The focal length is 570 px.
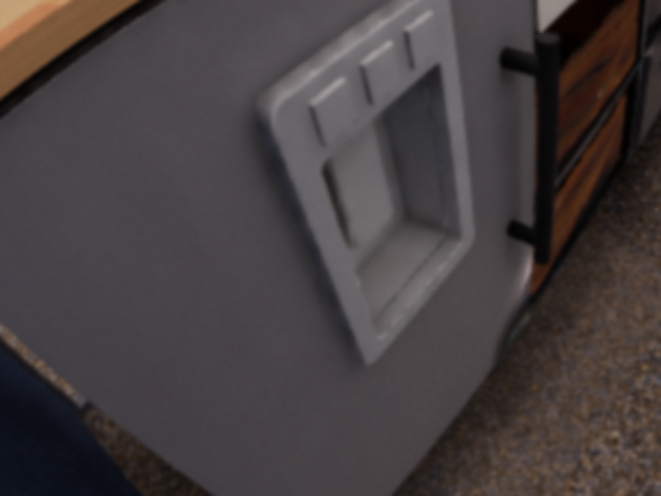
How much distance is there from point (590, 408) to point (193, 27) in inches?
21.37

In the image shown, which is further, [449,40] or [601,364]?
[601,364]

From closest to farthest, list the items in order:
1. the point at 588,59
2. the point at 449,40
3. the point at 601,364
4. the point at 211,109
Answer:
the point at 211,109 → the point at 449,40 → the point at 588,59 → the point at 601,364

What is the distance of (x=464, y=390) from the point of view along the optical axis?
1.719ft

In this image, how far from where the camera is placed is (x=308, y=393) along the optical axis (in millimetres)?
310

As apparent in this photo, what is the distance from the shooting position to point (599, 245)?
670mm

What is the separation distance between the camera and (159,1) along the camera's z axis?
0.525 ft

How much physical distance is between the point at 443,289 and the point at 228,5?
0.27 m

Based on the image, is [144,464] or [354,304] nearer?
[354,304]

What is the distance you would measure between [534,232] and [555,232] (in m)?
0.20

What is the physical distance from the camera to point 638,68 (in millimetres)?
619

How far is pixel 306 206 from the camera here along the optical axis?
229 mm

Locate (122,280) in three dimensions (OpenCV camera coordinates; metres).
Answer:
(-0.073, 0.011, 0.189)

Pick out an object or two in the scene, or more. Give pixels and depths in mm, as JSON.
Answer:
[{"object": "fridge door", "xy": [265, 328], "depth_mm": 259}]

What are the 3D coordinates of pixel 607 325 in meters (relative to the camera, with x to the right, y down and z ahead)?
(0.319, 0.090, 0.595)

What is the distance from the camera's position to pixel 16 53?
127 mm

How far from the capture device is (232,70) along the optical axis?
18.9 cm

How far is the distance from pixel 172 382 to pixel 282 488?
14.7 centimetres
